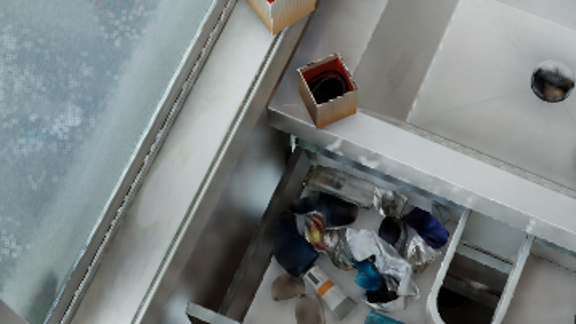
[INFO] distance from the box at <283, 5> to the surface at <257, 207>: 0.51 metres.
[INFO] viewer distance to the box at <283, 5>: 1.49 metres.
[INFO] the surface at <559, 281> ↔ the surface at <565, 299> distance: 0.03 metres.
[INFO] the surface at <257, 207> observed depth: 1.90 metres.
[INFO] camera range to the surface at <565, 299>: 1.80 metres.
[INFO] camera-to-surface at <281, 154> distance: 1.92 metres.
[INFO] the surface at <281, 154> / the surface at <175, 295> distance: 0.42 metres.
